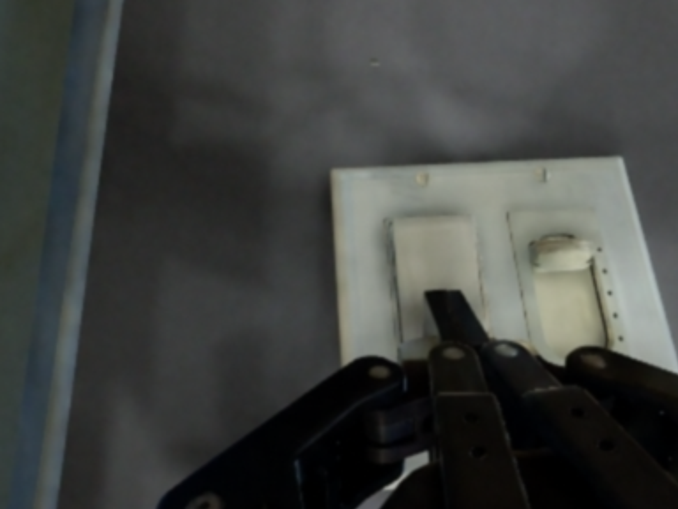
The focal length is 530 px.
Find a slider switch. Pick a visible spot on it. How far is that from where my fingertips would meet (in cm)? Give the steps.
Where the fingertips would meet: at (440, 319), depth ≈ 17.1 cm
Slider switch: at (539, 255), depth ≈ 18.5 cm
Forward = object depth - fingertip depth = 18.5 - 17.1 = 1.4 cm
Right of the fingertips ≈ 3.7 cm
Down from the fingertips ≈ -2.1 cm
Total distance = √(forward² + right² + down²) = √(1.4² + 3.7² + (-2.1)²) = 4.5 cm
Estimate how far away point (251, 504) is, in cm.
8.3
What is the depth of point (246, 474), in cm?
8.9
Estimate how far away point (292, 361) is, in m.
0.18
